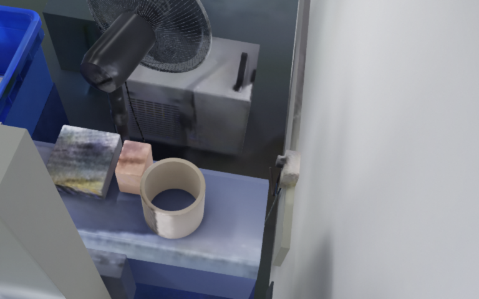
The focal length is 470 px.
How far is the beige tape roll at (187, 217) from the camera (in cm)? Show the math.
True span ≈ 11.2 cm
Opposite edges: (172, 157), (172, 238)
Span in pixels = 238 - 157 = 81 px
Depth = focal length × true span / span in pixels = 470 × 11.2 / 81 = 65.0 cm
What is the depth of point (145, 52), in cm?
122.2
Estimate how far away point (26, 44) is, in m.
1.366
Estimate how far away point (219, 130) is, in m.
1.869
